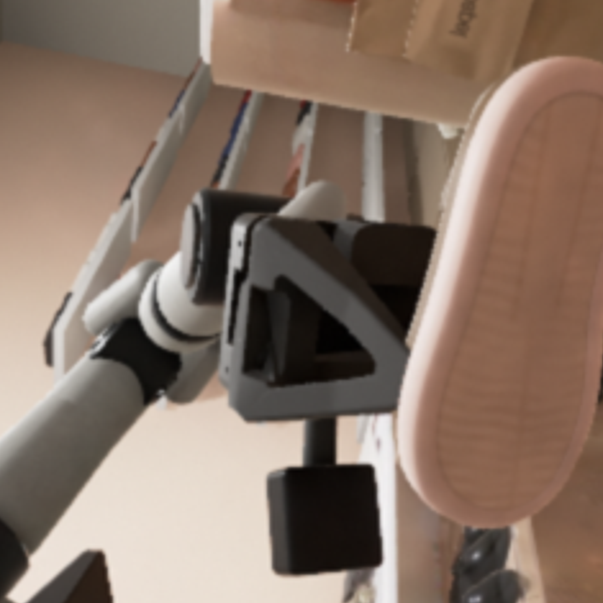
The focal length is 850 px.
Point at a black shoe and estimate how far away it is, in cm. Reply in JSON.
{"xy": [504, 586], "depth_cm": 161.3}
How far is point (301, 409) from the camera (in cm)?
25.9
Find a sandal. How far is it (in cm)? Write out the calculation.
Pixel: (488, 468)
Edges: (471, 525), (562, 56)
Span in pixels = √((562 - 471)² + (525 - 56)²) = 478 px
True span ≈ 12.9 cm
Depth = focal length × true span / span in pixels = 850 × 12.9 / 478 = 22.9 cm
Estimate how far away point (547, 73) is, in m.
0.20
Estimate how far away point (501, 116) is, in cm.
19.8
